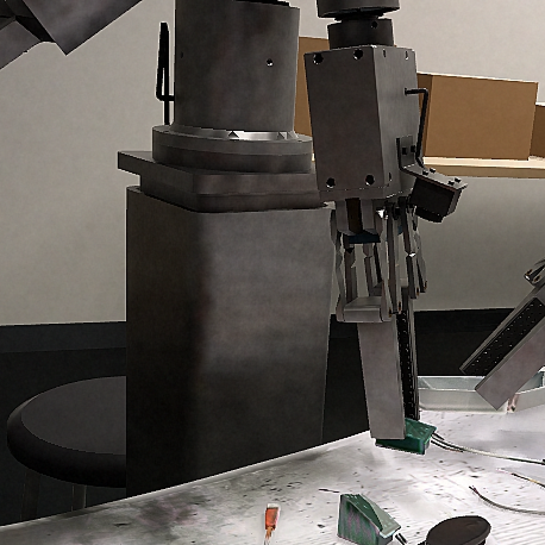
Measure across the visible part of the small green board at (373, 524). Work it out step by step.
Actual size ≈ 3.4 cm
Endpoints: (339, 511), (393, 532)
Apparent size = √((393 − 339)² + (532 − 511)²) = 58 px
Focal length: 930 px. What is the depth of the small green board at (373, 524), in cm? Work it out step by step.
Distance = focal length × actual size / apparent size = 930 × 3.4 / 58 = 54.5 cm
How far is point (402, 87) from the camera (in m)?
0.539
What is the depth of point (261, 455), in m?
0.812
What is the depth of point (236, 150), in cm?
72.6
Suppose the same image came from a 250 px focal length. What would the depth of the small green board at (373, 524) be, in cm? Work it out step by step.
Distance = focal length × actual size / apparent size = 250 × 3.4 / 58 = 14.7 cm
